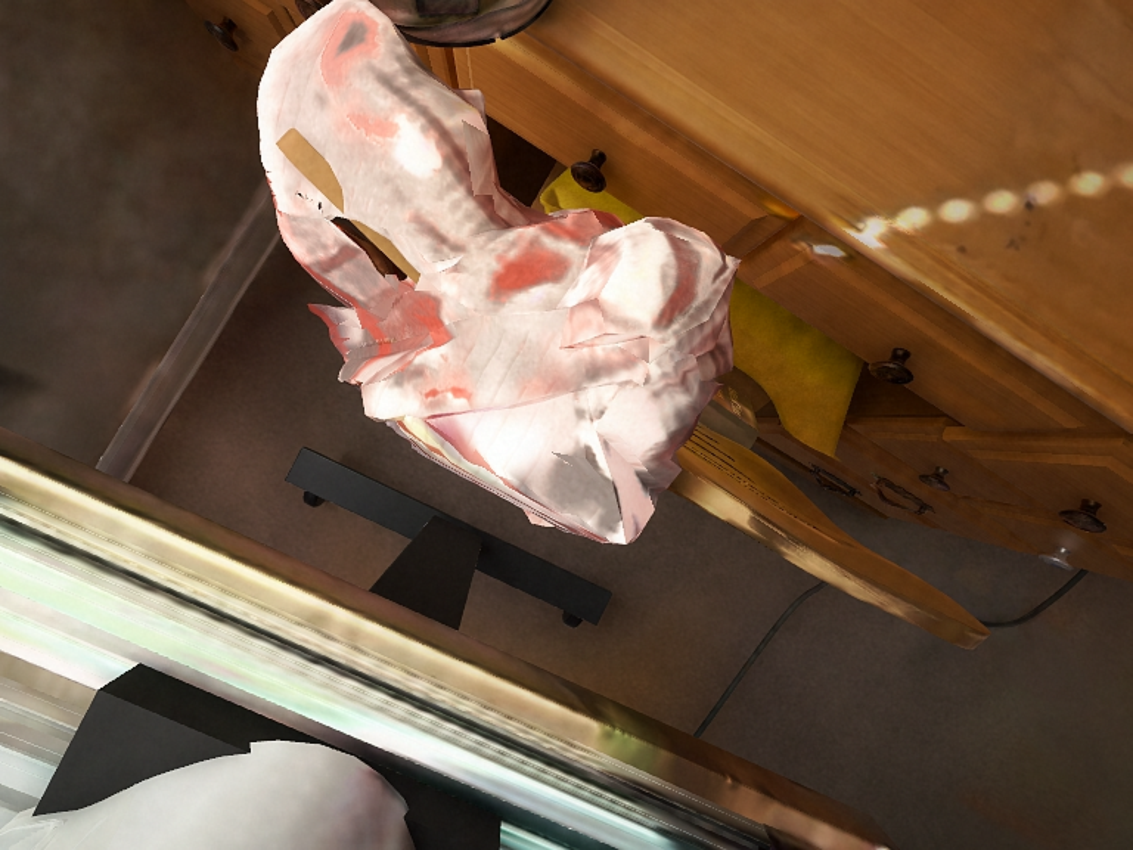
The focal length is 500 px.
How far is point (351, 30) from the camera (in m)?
0.19
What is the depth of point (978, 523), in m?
0.68
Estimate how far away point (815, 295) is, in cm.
36.9
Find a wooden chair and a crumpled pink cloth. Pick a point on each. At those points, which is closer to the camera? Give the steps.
Wooden chair: pixel (729, 495), depth ≈ 21.4 cm
Crumpled pink cloth: pixel (565, 340), depth ≈ 17.7 cm
Comparison: 17.7 < 21.4
Closer: crumpled pink cloth
